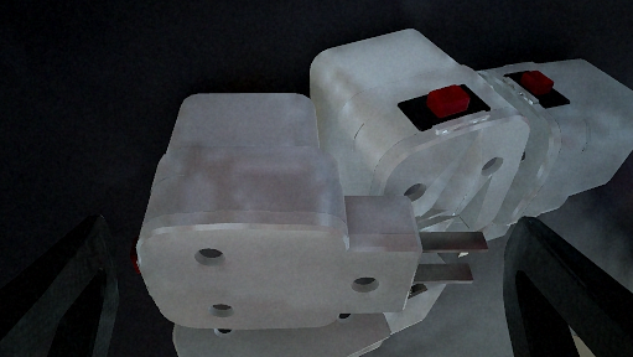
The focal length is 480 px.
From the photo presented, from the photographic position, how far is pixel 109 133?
12.7cm

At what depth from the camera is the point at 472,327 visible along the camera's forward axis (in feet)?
1.19

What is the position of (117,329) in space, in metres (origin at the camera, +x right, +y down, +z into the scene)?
(-0.079, 0.060, 0.188)

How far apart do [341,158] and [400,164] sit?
0.03 m

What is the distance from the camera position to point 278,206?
9.6cm

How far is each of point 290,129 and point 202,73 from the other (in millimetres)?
31

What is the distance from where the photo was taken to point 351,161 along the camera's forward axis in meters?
0.12

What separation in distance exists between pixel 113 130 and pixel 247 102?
38 millimetres

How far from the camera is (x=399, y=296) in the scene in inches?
4.42

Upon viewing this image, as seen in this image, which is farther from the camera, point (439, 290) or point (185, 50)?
point (439, 290)

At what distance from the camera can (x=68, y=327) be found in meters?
0.10

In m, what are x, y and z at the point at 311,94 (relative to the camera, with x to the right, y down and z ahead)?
(-0.002, -0.025, 0.142)

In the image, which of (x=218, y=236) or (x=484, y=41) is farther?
(x=484, y=41)

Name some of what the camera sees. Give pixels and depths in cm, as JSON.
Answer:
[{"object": "white electrical fitting", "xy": [247, 264], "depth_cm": 10.1}]

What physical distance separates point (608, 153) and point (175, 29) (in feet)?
0.46

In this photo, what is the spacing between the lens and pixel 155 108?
0.417ft

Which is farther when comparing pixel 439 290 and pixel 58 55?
pixel 439 290

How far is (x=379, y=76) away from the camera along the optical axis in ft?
0.41
